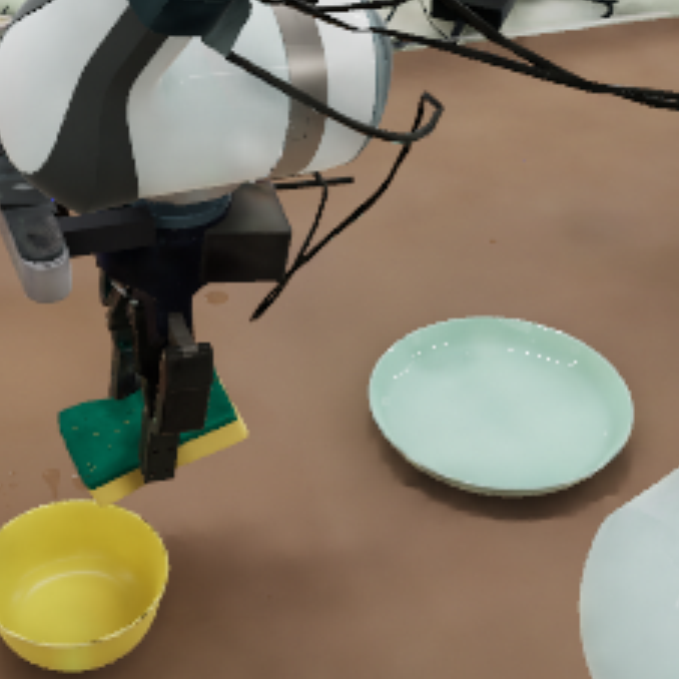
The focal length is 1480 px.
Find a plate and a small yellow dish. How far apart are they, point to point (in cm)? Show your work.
Plate: at (578, 419), depth ≈ 106.5 cm
Small yellow dish: at (82, 569), depth ≈ 97.0 cm
Offset in the image plane ≈ 36.2 cm
Depth offset = 106.5 − 97.0 = 9.5 cm
Straight-line distance = √(offset in the image plane² + depth offset²) = √(36.2² + 9.5²) = 37.4 cm
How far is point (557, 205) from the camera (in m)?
1.289
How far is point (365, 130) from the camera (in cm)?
64.7
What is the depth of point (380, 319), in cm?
117.3
